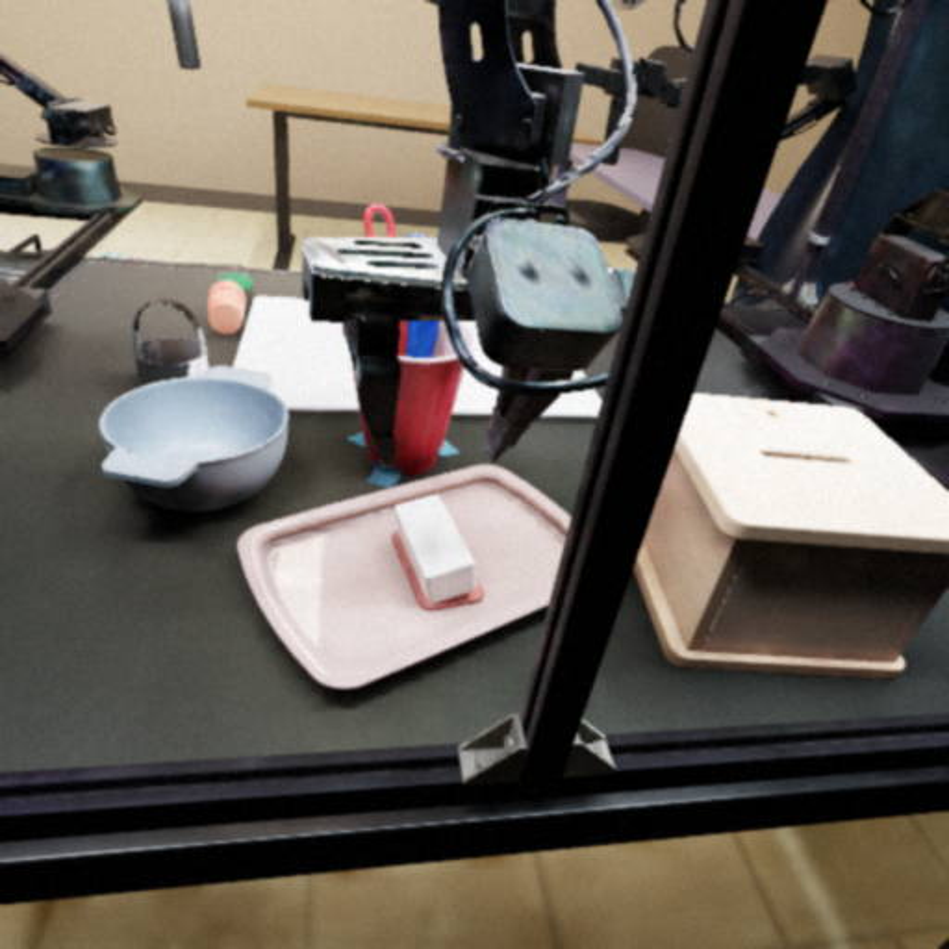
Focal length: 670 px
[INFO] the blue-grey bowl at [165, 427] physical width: 13.0 cm.
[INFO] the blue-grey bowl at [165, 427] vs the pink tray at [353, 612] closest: The pink tray.
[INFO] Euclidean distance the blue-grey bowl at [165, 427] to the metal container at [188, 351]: 13.3 cm.
